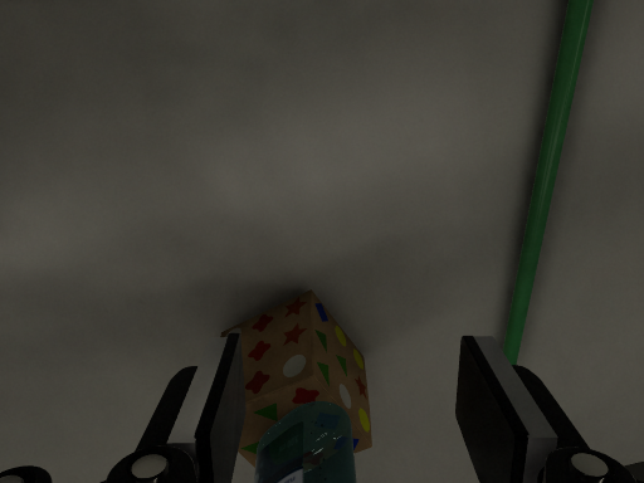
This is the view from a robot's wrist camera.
Relative to the camera, the surface at (487, 305) sits at a depth of 264 mm.
The green stick at (526, 279) lies at roughly 246 mm from the camera.
As for the surface at (88, 315) and the surface at (266, 474), the farther away is the surface at (88, 315).
The camera is separated from the surface at (50, 89) by 199 mm.
Along the camera's viewing axis, the surface at (438, 193) is 228 mm out.
